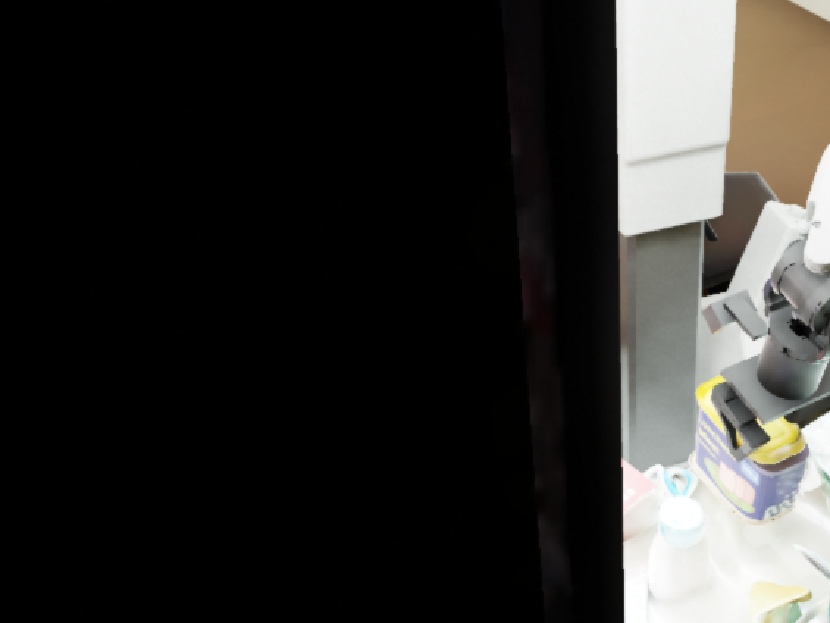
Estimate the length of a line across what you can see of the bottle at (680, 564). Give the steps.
True size ≈ 6.0 cm
Opposite edges: (649, 567), (710, 563)
Size in the image = √((710 − 649)² + (567 − 563)²) = 61 px
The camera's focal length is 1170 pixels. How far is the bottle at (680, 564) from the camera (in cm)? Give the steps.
Depth = focal length × true size ÷ size in the image = 1170 × 6.0 ÷ 61 = 115.1 cm
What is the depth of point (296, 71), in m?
0.466
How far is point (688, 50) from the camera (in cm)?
151.4
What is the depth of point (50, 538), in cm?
53.0
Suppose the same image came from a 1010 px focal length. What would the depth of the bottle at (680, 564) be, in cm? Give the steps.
Depth = focal length × true size ÷ size in the image = 1010 × 6.0 ÷ 61 = 99.3 cm
